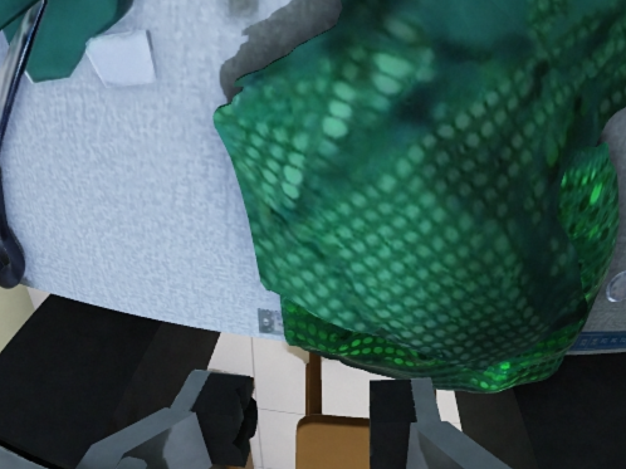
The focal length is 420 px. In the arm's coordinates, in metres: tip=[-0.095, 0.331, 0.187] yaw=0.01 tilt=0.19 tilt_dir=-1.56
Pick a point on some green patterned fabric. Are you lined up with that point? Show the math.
Green patterned fabric: pixel (434, 59)
Spot straight below the gripper: (333, 224)
Gap right in the image ≈ 0.041 m
Gap up in the image ≈ 0.070 m
Image right, in the arm's axes = (cos(yaw), sin(yaw)) = (cos(0.01), sin(0.01)) = (1.000, 0.010)
Image up, in the arm's axes = (-sin(yaw), cos(yaw)) = (-0.010, 1.000)
Move = gap right * image right + gap up * image up = 0.041 * (1.000, 0.010) + 0.070 * (-0.010, 1.000) = (0.040, 0.070) m
Goal = tip + move = (-0.095, 0.331) + (0.040, 0.070) = (-0.055, 0.401) m
Distance to move = sqrt(0.040^2 + 0.070^2) = 0.081 m
Lined up (within 0.02 m)? 0.081 >= 0.02, so no
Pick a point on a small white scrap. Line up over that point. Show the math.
Small white scrap: pixel (121, 68)
Spot straight below the gripper: (333, 224)
Gap right in the image ≈ -0.109 m
Gap up in the image ≈ 0.070 m
Image right, in the arm's axes = (cos(yaw), sin(yaw)) = (cos(0.01), sin(0.01)) = (1.000, 0.010)
Image up, in the arm's axes = (-sin(yaw), cos(yaw)) = (-0.010, 1.000)
Move = gap right * image right + gap up * image up = -0.109 * (1.000, 0.010) + 0.070 * (-0.010, 1.000) = (-0.110, 0.069) m
Goal = tip + move = (-0.095, 0.331) + (-0.110, 0.069) = (-0.205, 0.400) m
Distance to move = sqrt((-0.110)^2 + 0.069^2) = 0.130 m
Lined up before moving (within 0.02 m)? 0.130 >= 0.02, so no
